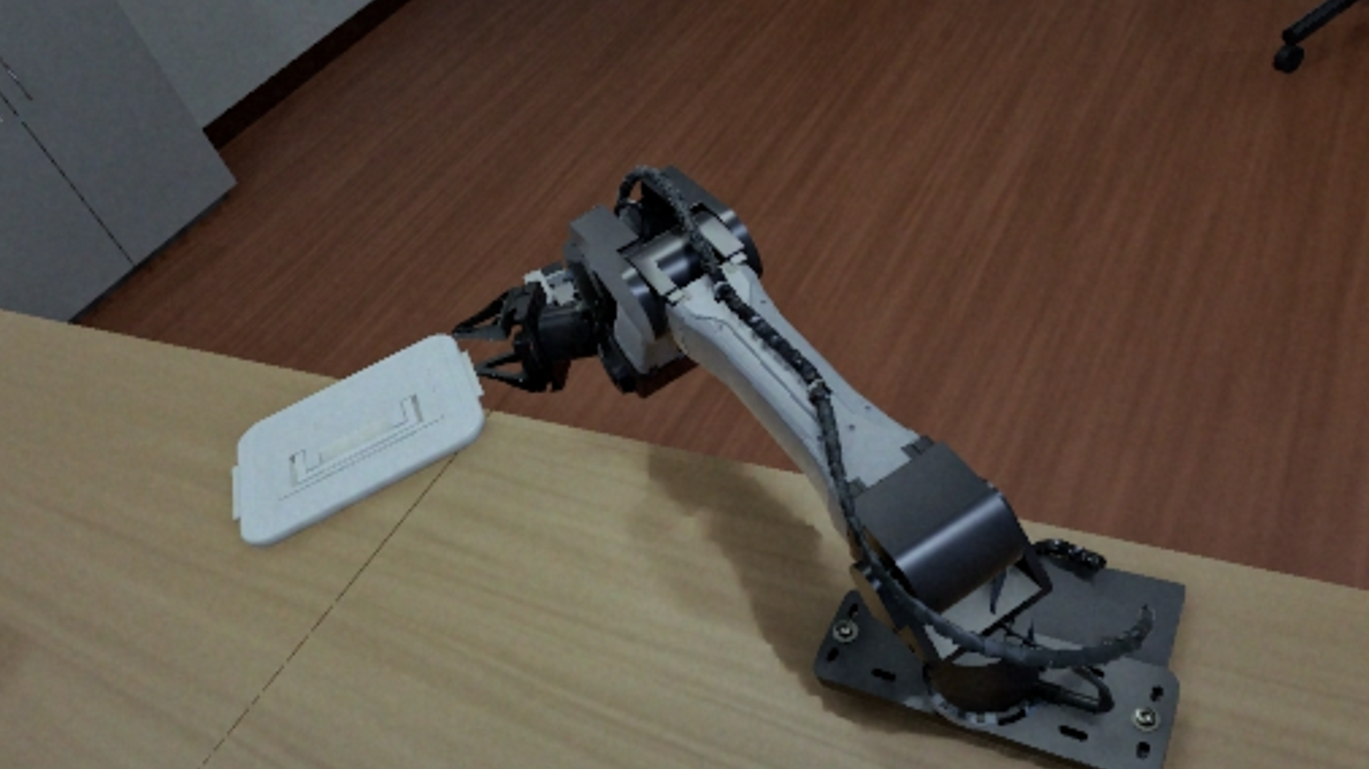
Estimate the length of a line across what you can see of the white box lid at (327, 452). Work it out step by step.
Actual size ≈ 26.0 cm
Opposite edges: (232, 500), (475, 379)
Size in pixels = √((475 − 232)² + (500 − 379)²) = 271 px
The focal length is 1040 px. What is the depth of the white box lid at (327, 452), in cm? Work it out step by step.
Distance = focal length × actual size ÷ size in pixels = 1040 × 26.0 ÷ 271 = 99.8 cm
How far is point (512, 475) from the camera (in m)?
0.92
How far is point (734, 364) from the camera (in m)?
0.65
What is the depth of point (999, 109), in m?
2.41
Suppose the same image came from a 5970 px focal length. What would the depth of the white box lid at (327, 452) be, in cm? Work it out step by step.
Distance = focal length × actual size ÷ size in pixels = 5970 × 26.0 ÷ 271 = 572.8 cm
